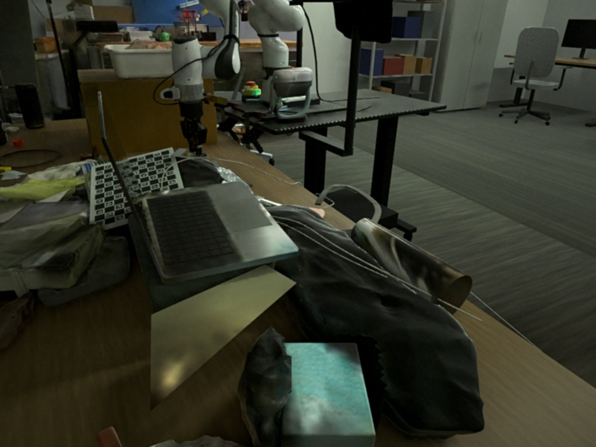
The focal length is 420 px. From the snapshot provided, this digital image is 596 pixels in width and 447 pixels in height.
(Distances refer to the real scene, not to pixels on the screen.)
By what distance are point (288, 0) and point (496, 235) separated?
1808 mm

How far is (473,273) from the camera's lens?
2.172 meters

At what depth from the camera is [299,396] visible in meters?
0.489

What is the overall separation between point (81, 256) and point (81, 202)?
24.1cm

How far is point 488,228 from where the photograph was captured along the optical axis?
2.643 meters

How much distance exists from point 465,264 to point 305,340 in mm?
1795

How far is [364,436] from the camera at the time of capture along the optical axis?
44.5 cm

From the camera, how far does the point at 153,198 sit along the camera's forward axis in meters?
0.886

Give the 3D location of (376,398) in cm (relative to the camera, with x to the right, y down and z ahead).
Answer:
(9.9, 22.2, 53.2)

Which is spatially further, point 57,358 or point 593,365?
point 593,365

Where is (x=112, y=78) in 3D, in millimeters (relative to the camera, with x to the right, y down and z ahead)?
(-669, -523, 1511)

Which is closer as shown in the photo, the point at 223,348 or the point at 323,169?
the point at 223,348

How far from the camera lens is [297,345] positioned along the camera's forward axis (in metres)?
0.565

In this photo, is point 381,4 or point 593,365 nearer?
point 381,4

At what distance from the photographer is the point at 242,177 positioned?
1370mm

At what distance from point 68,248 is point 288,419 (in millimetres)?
524

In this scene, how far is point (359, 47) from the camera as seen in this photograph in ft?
4.396
